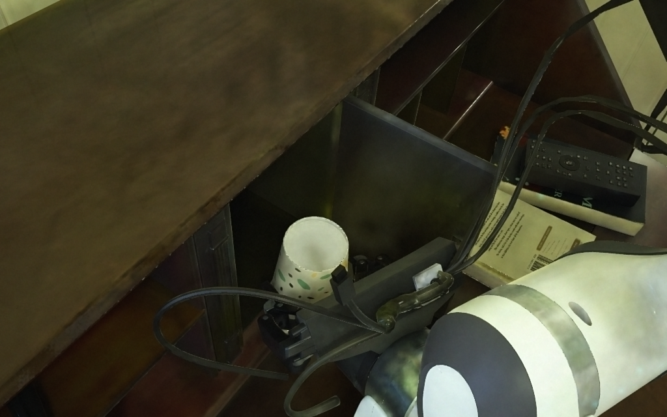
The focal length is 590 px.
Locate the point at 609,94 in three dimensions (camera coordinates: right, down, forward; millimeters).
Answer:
(380, -158, 814)

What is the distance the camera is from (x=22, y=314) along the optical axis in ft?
1.075

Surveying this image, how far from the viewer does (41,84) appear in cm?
45.4

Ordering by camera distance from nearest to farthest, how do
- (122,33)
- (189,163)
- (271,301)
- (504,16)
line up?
(189,163)
(122,33)
(271,301)
(504,16)

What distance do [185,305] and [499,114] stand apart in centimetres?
57.5

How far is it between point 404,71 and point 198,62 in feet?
0.945

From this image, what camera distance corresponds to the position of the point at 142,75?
1.538 ft

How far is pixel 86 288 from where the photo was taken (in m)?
0.341

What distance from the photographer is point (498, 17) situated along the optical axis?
83.6cm

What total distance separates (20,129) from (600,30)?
1152 mm

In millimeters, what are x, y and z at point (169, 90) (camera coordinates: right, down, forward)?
(-128, -92, 460)

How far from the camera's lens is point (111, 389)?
16.77 inches

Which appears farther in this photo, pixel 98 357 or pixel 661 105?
pixel 98 357

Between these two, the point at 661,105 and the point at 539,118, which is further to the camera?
the point at 539,118

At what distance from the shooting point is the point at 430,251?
0.449 metres

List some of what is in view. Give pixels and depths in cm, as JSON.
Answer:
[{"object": "remote control", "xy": [621, 187], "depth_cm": 70.7}]

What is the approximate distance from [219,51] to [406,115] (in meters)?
0.294

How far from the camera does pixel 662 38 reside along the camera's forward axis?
0.298 m
